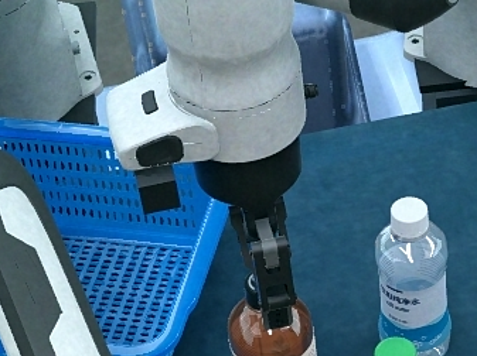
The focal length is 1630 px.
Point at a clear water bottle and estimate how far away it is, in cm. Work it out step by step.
Pixel: (401, 295)
Edge pixels: (381, 294), (445, 291)
Size in pixels = sqrt((445 - 381)**2 + (294 - 291)**2) = 64 px
True size ~ 5.4 cm
Distance = focal length * true size / size in pixels = 1630 * 5.4 / 64 = 137.5 cm
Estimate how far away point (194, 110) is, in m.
1.047
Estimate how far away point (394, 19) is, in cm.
103.5
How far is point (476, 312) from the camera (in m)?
1.445
